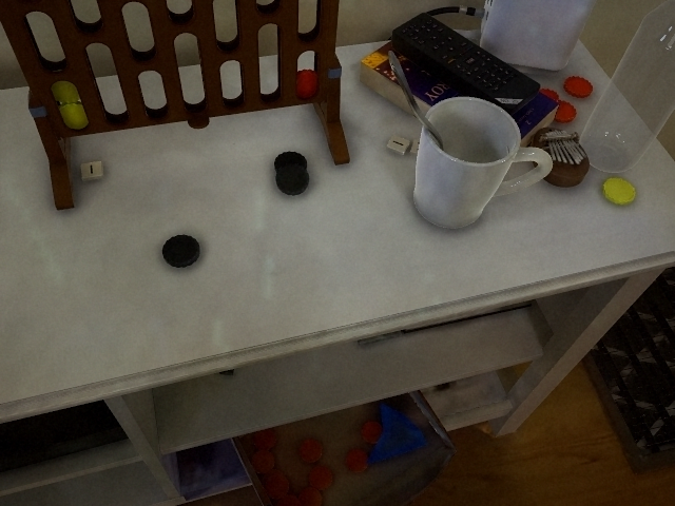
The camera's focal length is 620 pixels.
### Say which is nearer to the lens: the red disc at (275, 490) or the brown game rack at (195, 116).
Options: the brown game rack | the red disc
the brown game rack

### depth of pixel (602, 249)
Options: 58.2 cm | 88.8 cm | 38.1 cm
58.2 cm

### what depth is pixel (340, 183) at
Options: 60.5 cm | 116.2 cm
60.5 cm

### What distance is the white mug at (468, 152) from the camera at?
Options: 16.4 cm | 58.6 cm | 31.0 cm
58.6 cm

### What depth does the camera see the yellow disc at (614, 190) at?
Options: 108.0 cm | 61.9 cm
61.9 cm

### What distance separates pixel (62, 489) from the camera?
Options: 88.5 cm | 150.8 cm
88.5 cm

### Say the depth of pixel (400, 416).
Options: 91.1 cm | 183.9 cm
91.1 cm

### Could you estimate how far pixel (438, 280) is from the camera?
Options: 104.4 cm | 54.9 cm
54.9 cm

